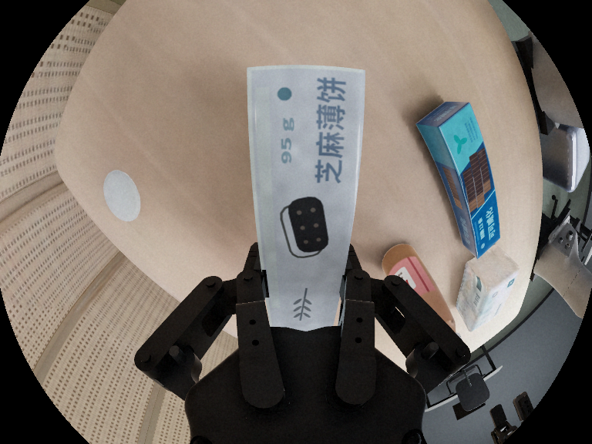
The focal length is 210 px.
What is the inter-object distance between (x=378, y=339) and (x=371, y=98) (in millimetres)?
435

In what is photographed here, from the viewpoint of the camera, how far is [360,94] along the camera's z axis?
6.5 cm

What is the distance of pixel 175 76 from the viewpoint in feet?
0.503

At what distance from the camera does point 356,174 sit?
80mm

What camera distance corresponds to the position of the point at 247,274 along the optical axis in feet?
0.320

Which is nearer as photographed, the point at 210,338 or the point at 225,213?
the point at 210,338

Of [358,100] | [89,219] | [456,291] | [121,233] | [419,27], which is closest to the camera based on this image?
[358,100]

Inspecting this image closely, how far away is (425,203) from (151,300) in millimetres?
1143

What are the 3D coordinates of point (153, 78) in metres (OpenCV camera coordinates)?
(-0.153, -0.155, 0.150)

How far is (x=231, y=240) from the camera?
0.808 feet

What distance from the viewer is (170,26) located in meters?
0.122

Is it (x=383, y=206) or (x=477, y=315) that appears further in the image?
(x=477, y=315)

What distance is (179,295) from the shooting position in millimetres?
298

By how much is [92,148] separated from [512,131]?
606 millimetres

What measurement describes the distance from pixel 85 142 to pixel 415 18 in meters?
0.441

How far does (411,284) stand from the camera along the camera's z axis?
7.67 inches

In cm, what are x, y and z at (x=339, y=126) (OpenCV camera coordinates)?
(1.6, -3.6, 7.1)

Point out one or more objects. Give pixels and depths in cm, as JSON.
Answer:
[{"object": "white tissue pack", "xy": [474, 294], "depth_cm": 25.6}, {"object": "white cookie box", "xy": [312, 253], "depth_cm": 9.9}, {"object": "blue cookie box", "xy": [452, 132], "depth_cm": 14.6}]
